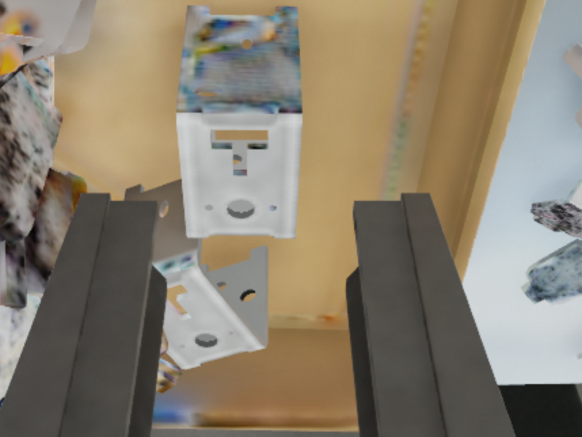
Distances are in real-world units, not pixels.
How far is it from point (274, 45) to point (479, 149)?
4.2 cm

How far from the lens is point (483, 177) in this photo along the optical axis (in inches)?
6.11

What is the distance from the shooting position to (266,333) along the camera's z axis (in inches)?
7.73

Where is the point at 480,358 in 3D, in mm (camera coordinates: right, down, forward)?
(25, 18, 109)

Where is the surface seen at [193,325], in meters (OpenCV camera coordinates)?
(-0.022, 0.024, 0.185)

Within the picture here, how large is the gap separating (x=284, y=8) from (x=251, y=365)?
10.5cm

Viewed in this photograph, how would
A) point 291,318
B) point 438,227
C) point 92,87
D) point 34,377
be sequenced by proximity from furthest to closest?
1. point 291,318
2. point 92,87
3. point 438,227
4. point 34,377

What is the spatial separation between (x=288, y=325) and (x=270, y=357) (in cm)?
1.3

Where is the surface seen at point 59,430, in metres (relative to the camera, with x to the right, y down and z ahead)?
(-0.028, 0.025, 0.100)

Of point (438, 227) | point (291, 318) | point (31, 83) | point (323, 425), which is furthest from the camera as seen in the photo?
point (291, 318)

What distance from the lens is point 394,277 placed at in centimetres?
12.1

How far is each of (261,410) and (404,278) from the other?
0.347ft

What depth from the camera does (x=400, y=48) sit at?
171mm

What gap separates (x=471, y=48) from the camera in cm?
15.5

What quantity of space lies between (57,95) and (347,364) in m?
0.108

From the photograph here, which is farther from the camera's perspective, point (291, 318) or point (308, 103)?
point (291, 318)

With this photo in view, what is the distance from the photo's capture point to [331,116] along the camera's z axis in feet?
0.602

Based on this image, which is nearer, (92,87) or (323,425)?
(92,87)

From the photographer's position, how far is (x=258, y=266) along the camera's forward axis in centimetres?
21.0

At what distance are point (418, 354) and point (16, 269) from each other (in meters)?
0.069

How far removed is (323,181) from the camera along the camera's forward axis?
19.8cm

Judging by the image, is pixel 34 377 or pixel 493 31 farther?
pixel 493 31

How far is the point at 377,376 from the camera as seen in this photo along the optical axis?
108 millimetres
